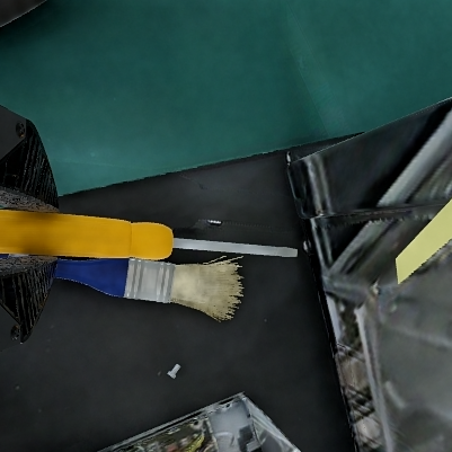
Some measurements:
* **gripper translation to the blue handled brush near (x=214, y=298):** 0.071 m right; 0.037 m down; 0.073 m forward
